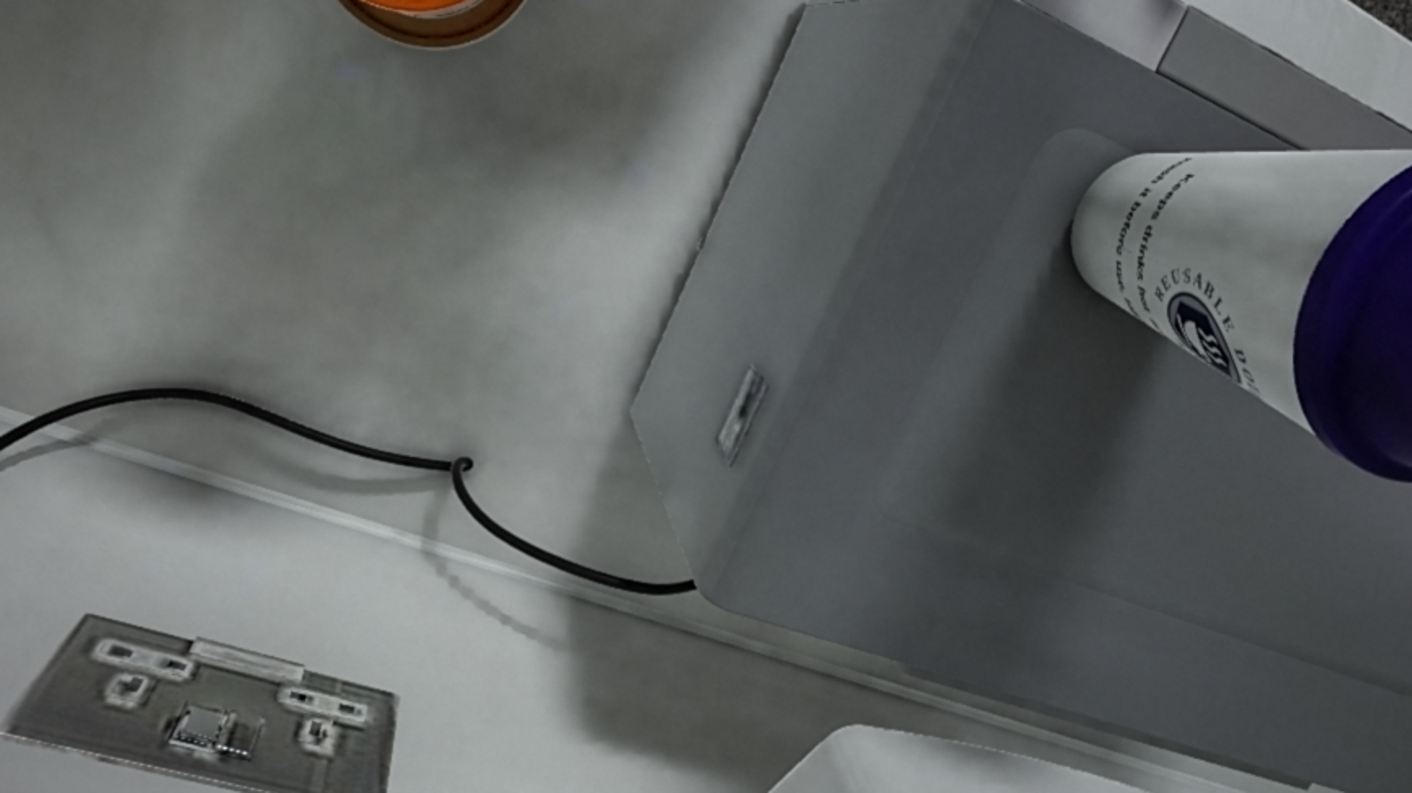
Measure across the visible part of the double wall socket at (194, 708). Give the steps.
Actual size ~ 14.9 cm
Opposite edges: (34, 674), (393, 752)
Size in the image = sqrt((393 - 34)**2 + (752 - 674)**2) = 367 px
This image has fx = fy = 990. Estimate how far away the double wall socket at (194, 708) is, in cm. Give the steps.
Depth = focal length * actual size / size in the image = 990 * 14.9 / 367 = 40.2 cm
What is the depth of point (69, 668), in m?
0.41
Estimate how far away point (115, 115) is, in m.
0.54
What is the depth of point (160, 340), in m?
0.58
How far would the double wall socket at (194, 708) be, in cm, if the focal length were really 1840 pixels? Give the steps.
Depth = focal length * actual size / size in the image = 1840 * 14.9 / 367 = 74.7 cm
